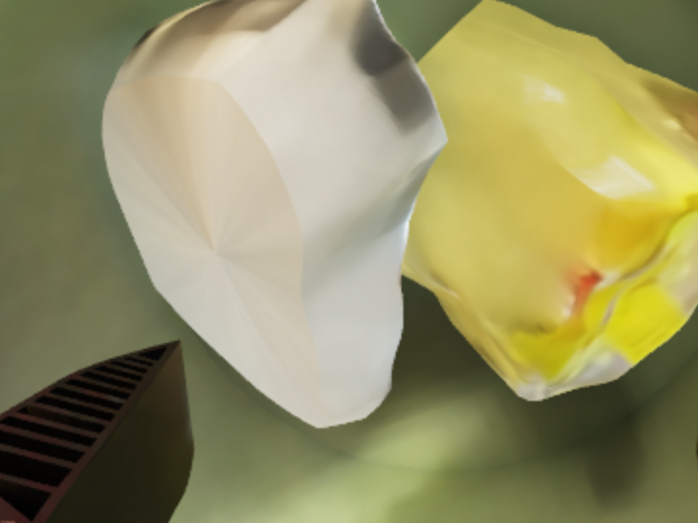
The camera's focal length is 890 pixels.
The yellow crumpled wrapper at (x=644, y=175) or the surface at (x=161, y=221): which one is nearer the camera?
the yellow crumpled wrapper at (x=644, y=175)
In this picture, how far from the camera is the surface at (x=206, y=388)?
about 33.1 centimeters
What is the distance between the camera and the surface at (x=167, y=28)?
about 25.8 centimeters
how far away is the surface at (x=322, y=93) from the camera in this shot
about 22.5 centimeters
